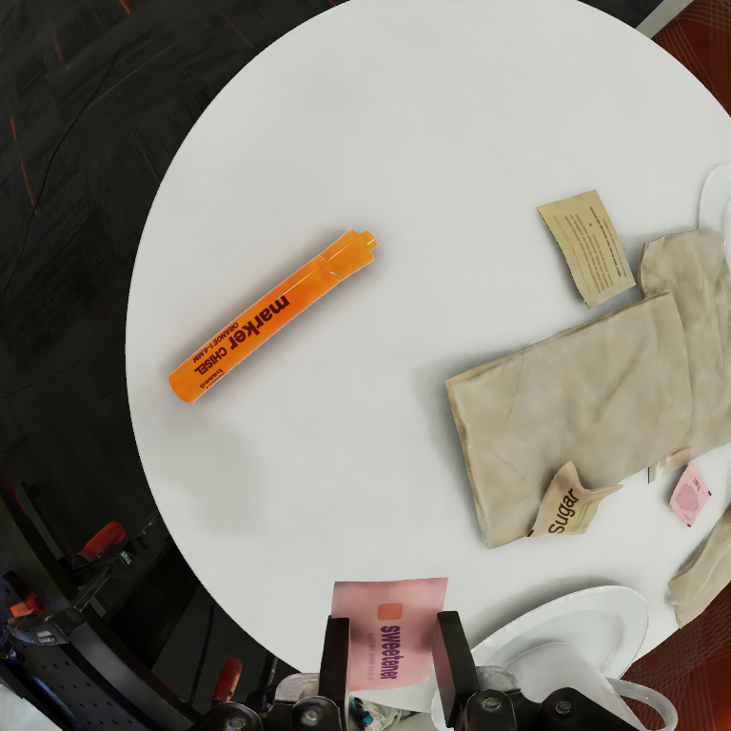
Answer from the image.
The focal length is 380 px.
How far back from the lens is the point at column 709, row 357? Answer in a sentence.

I'd estimate 19.1 cm.

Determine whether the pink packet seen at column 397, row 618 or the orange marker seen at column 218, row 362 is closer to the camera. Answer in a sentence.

The pink packet sits closer.

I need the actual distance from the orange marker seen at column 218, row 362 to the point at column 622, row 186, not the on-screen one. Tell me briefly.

Straight line: 26.0 cm.

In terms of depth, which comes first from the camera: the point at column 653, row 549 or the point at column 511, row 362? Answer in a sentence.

The point at column 511, row 362 is nearer.

